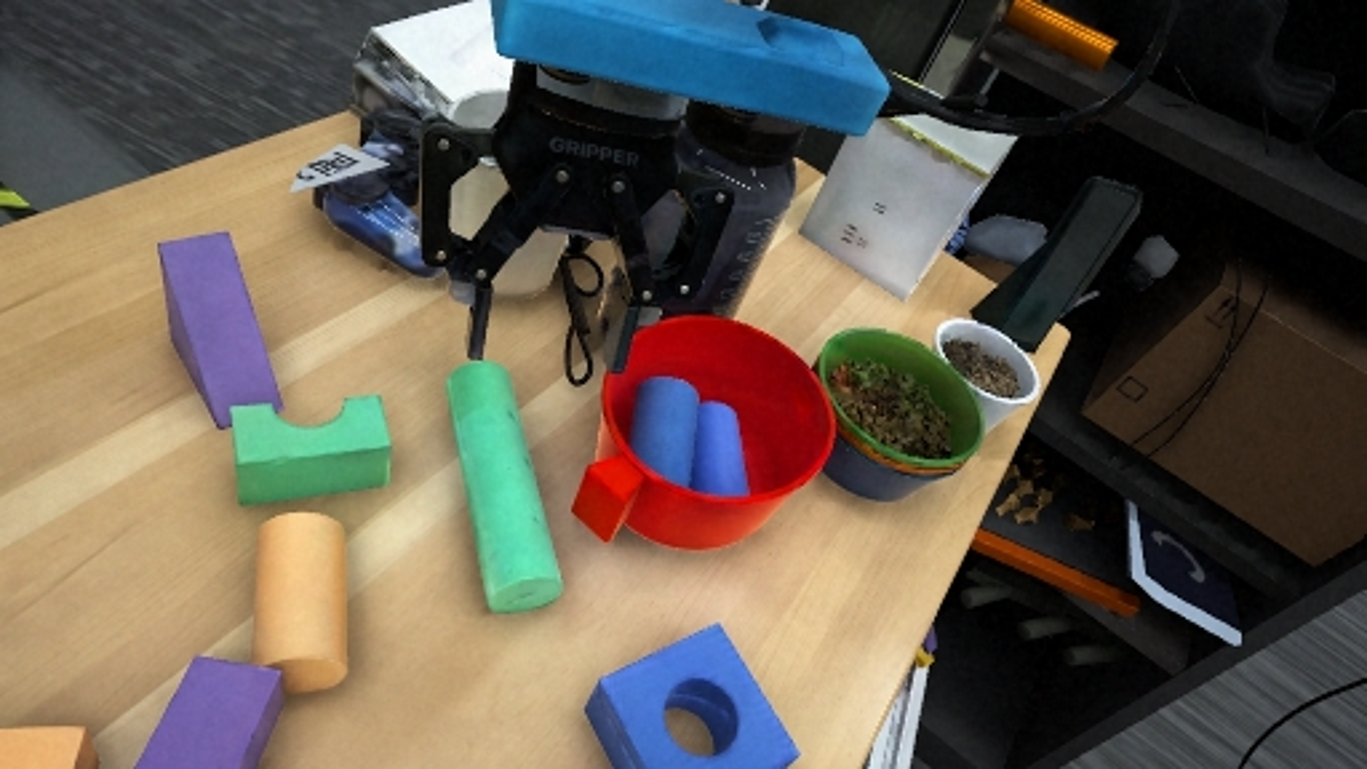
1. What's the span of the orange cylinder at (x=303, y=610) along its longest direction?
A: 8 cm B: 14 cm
A
